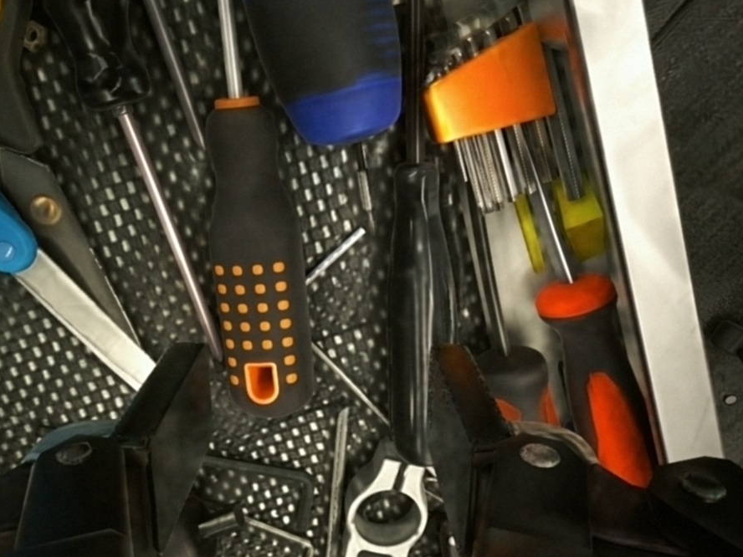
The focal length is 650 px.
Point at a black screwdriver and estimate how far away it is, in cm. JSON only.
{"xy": [261, 344], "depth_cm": 20.7}
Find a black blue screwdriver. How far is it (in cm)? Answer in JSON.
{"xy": [339, 99], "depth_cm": 17.7}
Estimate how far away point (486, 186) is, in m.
0.201
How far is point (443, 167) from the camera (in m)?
0.219
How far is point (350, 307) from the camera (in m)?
0.235
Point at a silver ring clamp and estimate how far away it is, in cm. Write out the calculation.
Position in the image: (384, 550)
Opposite edges: (344, 498), (427, 515)
Apparent span = sqrt((427 - 344)^2 + (515 - 498)^2) = 85 px
True span: about 3.2 cm
Depth = focal length * true span / apparent span = 650 * 3.2 / 85 = 24.5 cm
